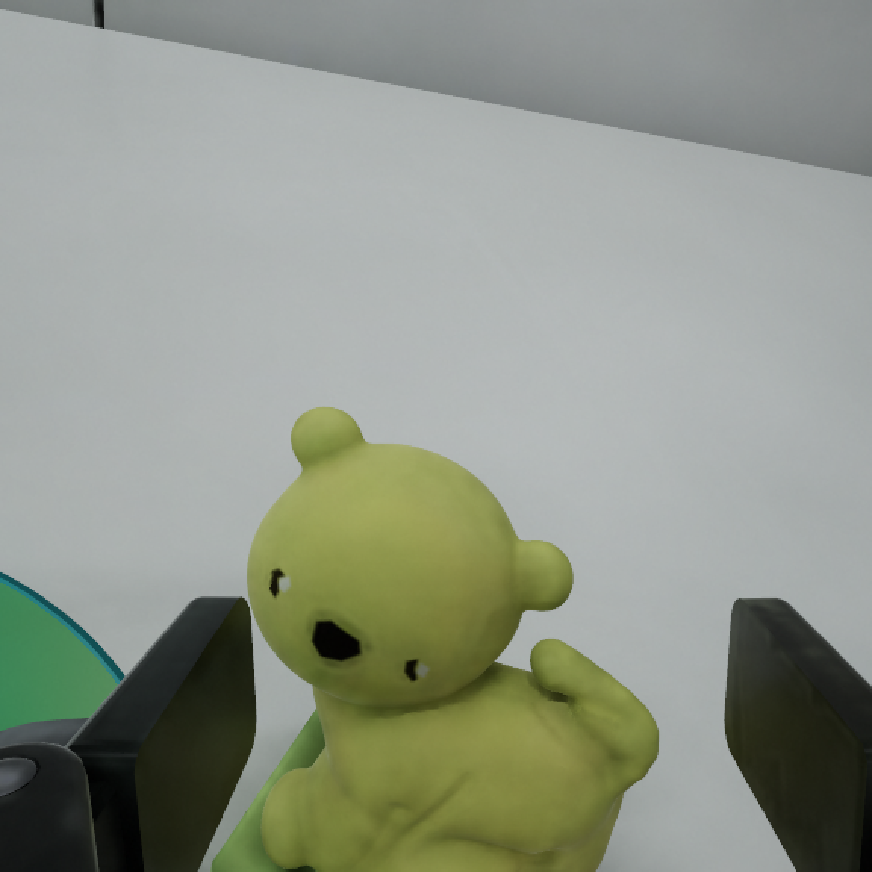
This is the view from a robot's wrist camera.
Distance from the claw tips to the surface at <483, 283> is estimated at thirty-five centimetres.
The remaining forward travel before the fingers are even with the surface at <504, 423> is twenty-four centimetres.
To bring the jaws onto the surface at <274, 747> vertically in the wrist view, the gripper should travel seven centimetres down.
